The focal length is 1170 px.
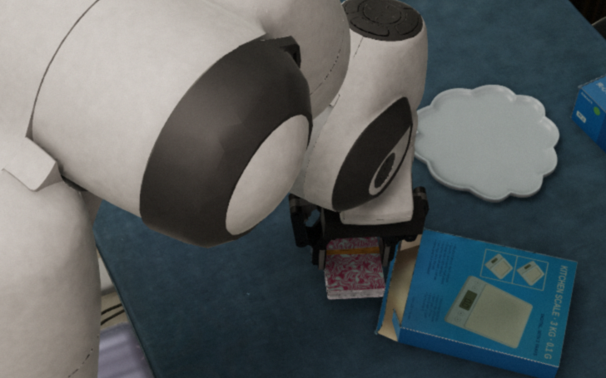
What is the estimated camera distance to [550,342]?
1217 millimetres

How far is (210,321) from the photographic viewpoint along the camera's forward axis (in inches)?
49.33

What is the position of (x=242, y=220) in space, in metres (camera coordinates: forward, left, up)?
(0.553, 0.028, -0.015)

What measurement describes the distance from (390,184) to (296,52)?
1.474ft

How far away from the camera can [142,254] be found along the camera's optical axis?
51.39 inches

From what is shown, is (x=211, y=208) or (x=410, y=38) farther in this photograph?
(x=410, y=38)

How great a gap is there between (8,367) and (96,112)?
0.456 ft

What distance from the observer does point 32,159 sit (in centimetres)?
55.6

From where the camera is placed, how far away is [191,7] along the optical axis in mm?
562

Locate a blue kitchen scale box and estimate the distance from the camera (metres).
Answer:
(439, 281), 1.260 metres

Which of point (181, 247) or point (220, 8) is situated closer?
point (220, 8)

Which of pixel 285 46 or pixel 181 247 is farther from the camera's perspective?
pixel 181 247

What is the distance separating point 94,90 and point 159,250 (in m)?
0.787

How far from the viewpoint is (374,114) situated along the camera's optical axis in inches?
36.70

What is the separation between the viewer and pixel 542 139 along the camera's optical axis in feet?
4.701

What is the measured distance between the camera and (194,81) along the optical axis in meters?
0.530

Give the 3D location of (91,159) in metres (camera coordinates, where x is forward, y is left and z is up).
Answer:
(0.545, 0.098, 0.014)

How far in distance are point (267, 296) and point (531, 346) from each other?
285mm
